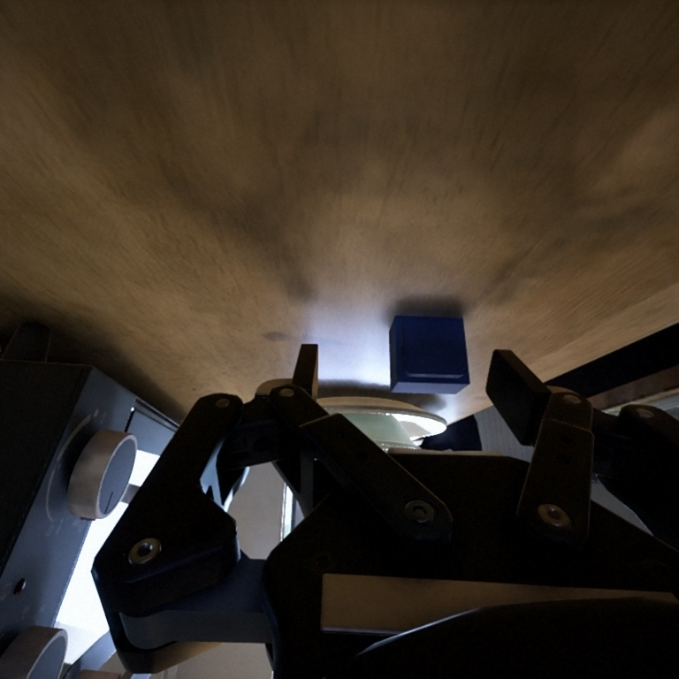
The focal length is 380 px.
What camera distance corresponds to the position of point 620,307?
16.1 cm

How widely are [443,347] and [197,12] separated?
13.3 centimetres

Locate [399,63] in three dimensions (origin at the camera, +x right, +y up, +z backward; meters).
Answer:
(0.011, 0.052, -0.071)

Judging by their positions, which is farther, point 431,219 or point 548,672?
point 431,219

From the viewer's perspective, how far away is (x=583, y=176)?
0.10 meters

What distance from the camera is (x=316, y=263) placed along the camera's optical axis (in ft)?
0.44

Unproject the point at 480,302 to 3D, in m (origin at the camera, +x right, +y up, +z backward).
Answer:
(0.060, 0.016, -0.161)

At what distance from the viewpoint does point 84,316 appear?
184mm

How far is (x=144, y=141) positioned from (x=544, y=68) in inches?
3.41

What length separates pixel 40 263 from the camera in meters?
0.14

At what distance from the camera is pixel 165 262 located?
137 mm

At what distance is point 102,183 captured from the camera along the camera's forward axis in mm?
102

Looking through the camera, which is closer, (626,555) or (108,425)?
(626,555)

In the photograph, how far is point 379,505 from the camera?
0.07 meters

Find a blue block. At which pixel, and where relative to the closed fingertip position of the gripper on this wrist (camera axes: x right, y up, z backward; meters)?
[415, 367], offset (0.004, -0.003, 0.012)

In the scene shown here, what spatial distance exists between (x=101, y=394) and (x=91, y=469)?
3.9 cm

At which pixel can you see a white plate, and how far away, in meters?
[423,423], 0.367 meters

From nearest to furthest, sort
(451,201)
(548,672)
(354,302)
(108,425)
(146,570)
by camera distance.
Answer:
(548,672)
(146,570)
(451,201)
(354,302)
(108,425)

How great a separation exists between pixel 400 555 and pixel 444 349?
0.10 meters
